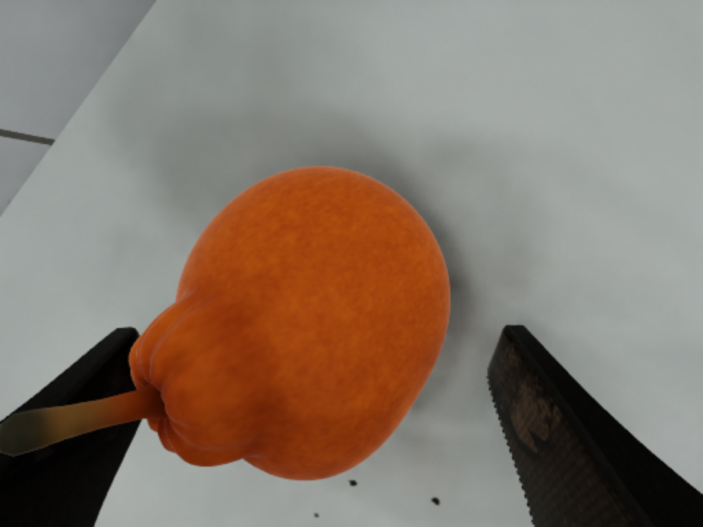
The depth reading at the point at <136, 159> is 166mm.
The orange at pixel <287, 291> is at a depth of 72mm.
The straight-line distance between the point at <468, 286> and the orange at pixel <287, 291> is 74mm.
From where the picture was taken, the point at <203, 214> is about 158mm away.
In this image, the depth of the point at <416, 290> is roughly 85mm.
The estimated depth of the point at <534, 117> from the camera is 106mm.
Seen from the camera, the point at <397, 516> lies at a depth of 149mm.
